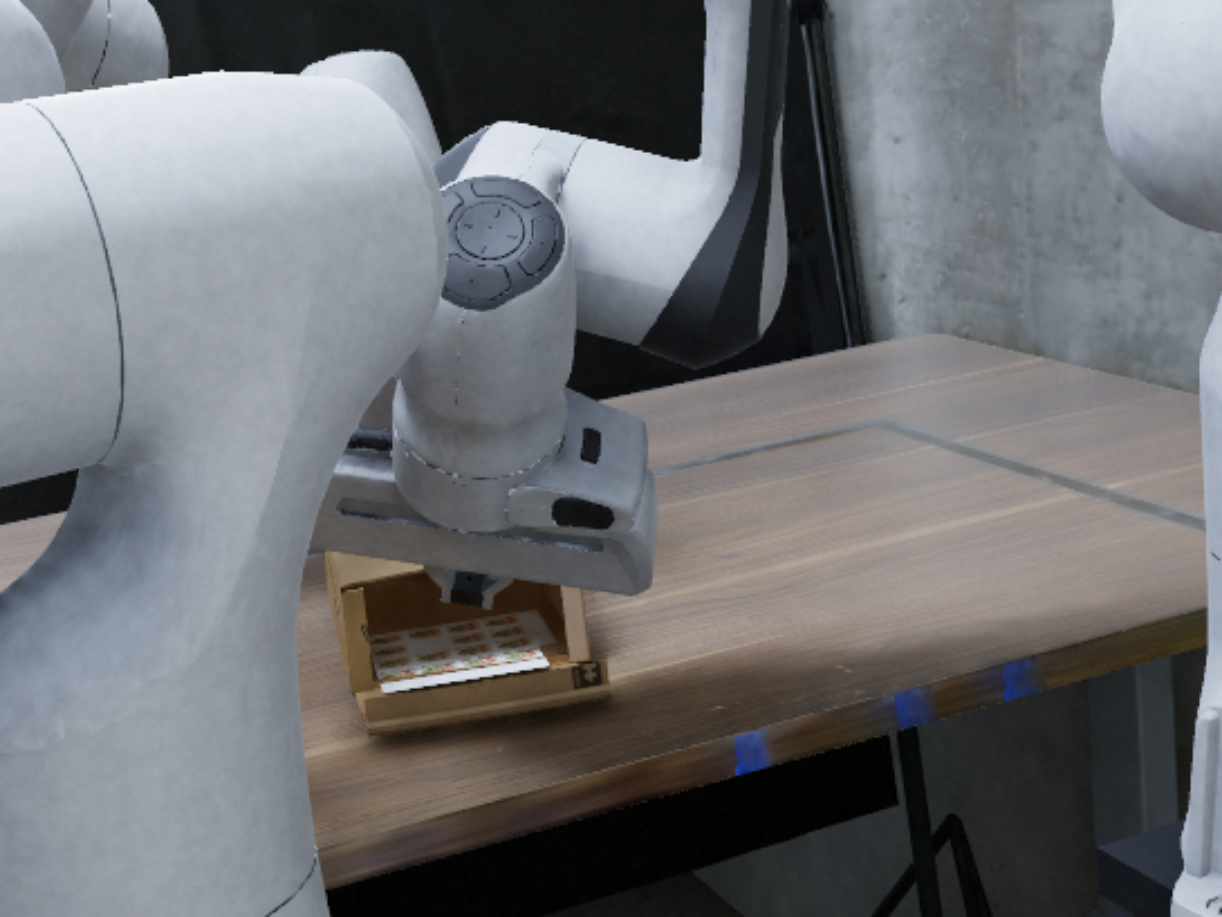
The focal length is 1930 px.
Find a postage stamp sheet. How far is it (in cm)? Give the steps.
Location: (480, 642)
Edges: (374, 664), (553, 635)
Span in pixels = sqrt((553 - 374)^2 + (664 - 635)^2) = 181 px
Real span: about 11.2 cm
Distance from the camera = focal length * real span / span in pixels = 1930 * 11.2 / 181 = 119.4 cm
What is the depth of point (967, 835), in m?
2.011
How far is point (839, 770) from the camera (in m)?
1.971
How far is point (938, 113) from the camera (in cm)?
184.7
